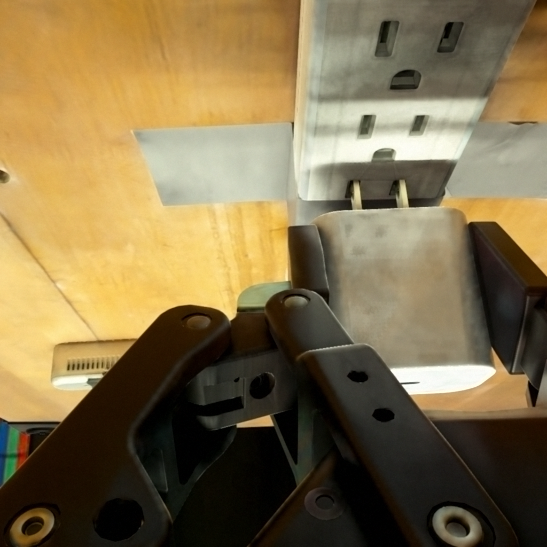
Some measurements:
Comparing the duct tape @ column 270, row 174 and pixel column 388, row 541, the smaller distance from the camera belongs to pixel column 388, row 541.
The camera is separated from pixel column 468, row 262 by 152 mm.
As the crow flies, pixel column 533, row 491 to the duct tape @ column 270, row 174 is 155 mm.
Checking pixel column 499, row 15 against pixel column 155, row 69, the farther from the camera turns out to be pixel column 155, row 69.
